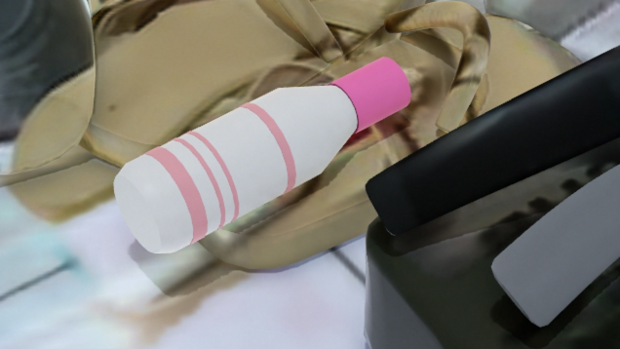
Depth estimate for pixel (418,85), please. Round it. Tell me briefly.
=> Close to 24in.
So how far away from us is pixel (471,174) in this picture? Round it. Tell me briefly.
=> Approximately 18in.
Between pixel (191,235) and pixel (418,85), what's the distance? Round it. Tell me briefly.
=> Just about 6in.
please estimate depth for pixel (295,205)
Round it. Tell me briefly.
=> Depth: 22in.
How far away from the viewer does pixel (228,19) sit? Round it. Tell me briefly.
=> Estimated at 25in.
